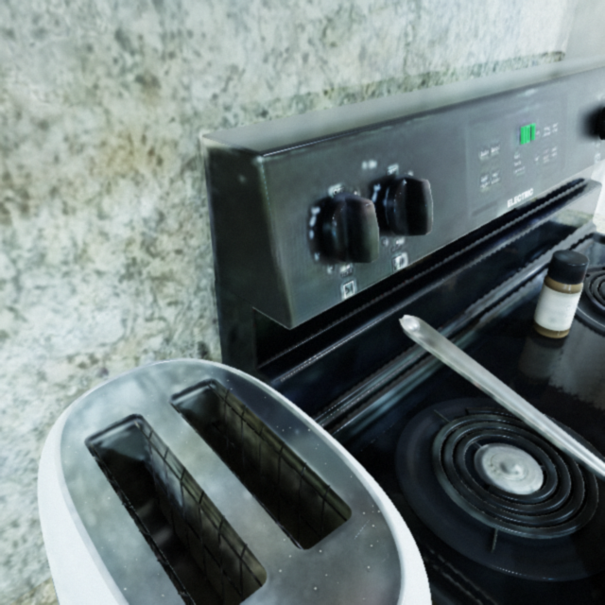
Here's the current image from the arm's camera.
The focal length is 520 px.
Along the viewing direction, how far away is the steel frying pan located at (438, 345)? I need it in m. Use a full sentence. Along the camera's viewing axis, the steel frying pan located at (438, 345) is 0.475 metres out.
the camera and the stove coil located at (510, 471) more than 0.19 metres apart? Yep
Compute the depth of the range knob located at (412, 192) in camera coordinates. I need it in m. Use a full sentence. Seen from the camera, the range knob located at (412, 192) lies at a depth of 0.425 metres.
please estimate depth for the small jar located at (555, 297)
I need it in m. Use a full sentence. Relative to the camera, the small jar located at (555, 297) sits at a depth of 0.629 metres.
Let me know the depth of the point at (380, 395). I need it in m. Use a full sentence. The point at (380, 395) is at a depth of 0.556 metres.
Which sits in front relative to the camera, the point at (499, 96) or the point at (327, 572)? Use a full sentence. Depth-wise, of the point at (499, 96) and the point at (327, 572), the nearer is the point at (327, 572).
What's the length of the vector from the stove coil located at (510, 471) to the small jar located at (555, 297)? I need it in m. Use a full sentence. Taking depth into account, the stove coil located at (510, 471) and the small jar located at (555, 297) are 0.259 metres apart.
